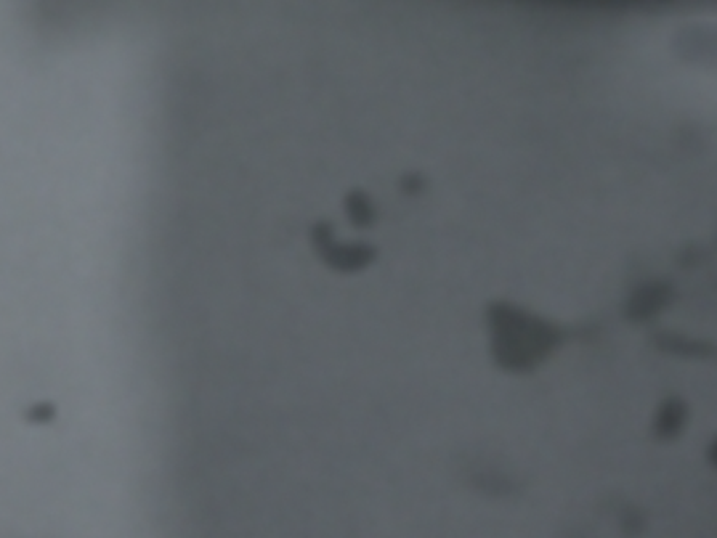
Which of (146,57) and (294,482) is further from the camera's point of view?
(146,57)

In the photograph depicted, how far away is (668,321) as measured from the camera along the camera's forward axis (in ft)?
0.713

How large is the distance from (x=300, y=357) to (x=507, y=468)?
1.69 inches

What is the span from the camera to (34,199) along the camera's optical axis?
0.868ft

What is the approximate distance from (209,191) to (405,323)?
0.159 feet

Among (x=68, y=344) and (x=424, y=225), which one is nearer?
(x=424, y=225)

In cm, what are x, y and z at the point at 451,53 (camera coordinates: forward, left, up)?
(24.0, -1.7, 3.9)

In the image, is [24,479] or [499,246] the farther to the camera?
[24,479]

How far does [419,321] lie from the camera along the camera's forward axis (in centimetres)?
23.1

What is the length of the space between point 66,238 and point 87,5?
5.0 centimetres

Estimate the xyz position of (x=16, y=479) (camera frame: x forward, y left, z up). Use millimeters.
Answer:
(253, 68, -42)

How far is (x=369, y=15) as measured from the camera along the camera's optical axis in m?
0.247

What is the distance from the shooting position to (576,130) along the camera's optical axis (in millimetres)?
229

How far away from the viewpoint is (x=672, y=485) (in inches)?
8.34

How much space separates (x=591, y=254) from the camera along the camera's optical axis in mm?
224

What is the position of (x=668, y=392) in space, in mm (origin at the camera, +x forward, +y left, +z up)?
(215, -50, -20)

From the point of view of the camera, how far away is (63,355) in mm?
255

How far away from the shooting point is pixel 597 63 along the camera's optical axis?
230 millimetres

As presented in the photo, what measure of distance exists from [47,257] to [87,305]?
15 millimetres

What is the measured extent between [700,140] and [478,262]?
0.137 feet

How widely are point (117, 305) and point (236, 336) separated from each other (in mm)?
27
